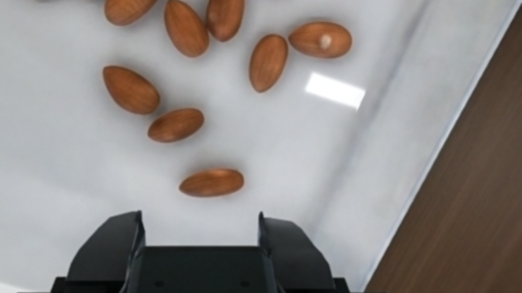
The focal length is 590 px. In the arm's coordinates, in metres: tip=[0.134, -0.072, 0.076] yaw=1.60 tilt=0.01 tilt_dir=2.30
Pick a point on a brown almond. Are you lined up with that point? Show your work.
Brown almond: at (213, 185)
Spot straight below the gripper: (200, 198)
Offset right in the image: about 0.004 m
Offset up in the image: about 0.009 m
Image right, in the arm's axes = (cos(yaw), sin(yaw)) = (cos(1.60), sin(1.60)) = (-0.029, 1.000)
Image up, in the arm's axes = (-sin(yaw), cos(yaw)) = (-1.000, -0.029)
Move = offset right * image right + offset up * image up = 0.004 * (-0.029, 1.000) + 0.009 * (-1.000, -0.029) = (-0.009, 0.004) m
Target = tip + move = (0.134, -0.072) + (-0.009, 0.004) = (0.125, -0.068) m
Length of the move = sqrt((-0.009)^2 + 0.004^2) = 0.010 m
Lined up (within 0.02 m)? 0.010 < 0.02, so yes
